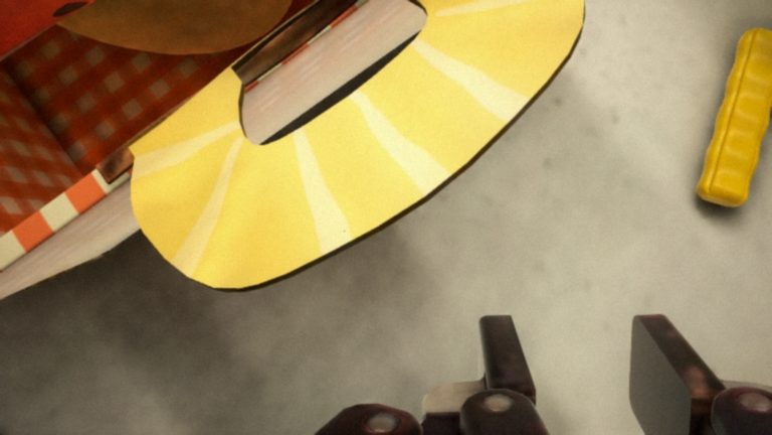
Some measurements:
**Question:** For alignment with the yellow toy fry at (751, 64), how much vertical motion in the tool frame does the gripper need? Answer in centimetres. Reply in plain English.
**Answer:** In tool coordinates, the vertical delta from the gripper's pointing axis to the yellow toy fry is 5.8 centimetres up.

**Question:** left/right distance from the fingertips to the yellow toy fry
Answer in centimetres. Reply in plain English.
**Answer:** Compared with the fingertips, the yellow toy fry sits off to the side by 6.1 centimetres to the right.

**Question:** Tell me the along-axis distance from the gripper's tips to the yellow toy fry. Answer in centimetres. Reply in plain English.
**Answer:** The yellow toy fry lies ahead of the gripper tips, along the gripper axis, by 7.2 centimetres.

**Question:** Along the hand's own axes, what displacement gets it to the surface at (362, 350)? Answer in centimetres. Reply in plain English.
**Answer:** In the end effector's own frame, reaching the surface at (362, 350) takes a move of 4.8 centimetres to the left, 2.2 centimetres down and 4.8 centimetres forward.

